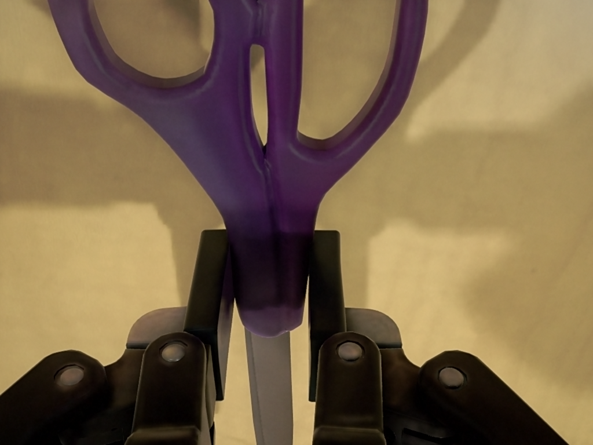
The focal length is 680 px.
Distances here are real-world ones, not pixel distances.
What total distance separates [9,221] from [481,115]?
146 millimetres

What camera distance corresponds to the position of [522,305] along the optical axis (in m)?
0.23

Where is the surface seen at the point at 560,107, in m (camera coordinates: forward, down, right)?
(0.193, -0.032, 0.075)

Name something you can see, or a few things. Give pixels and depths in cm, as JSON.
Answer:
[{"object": "purple scissors", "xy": [267, 294], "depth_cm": 17.2}]

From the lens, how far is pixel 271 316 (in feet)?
0.58

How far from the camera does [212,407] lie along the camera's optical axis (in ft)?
0.46

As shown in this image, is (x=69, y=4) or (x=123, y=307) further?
(x=123, y=307)

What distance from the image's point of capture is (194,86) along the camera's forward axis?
0.454 ft

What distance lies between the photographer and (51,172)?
0.665 ft

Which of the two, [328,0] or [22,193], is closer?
[328,0]

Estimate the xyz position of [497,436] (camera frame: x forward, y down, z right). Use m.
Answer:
(0.115, 0.036, 0.034)

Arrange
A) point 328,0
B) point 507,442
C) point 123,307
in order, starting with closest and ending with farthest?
point 507,442 → point 328,0 → point 123,307

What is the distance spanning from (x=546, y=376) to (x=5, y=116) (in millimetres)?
206

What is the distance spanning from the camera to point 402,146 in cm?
19.9

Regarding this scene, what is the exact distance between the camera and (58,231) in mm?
215

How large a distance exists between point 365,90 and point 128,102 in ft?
0.24

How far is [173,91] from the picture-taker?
139mm

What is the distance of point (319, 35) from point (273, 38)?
51 millimetres
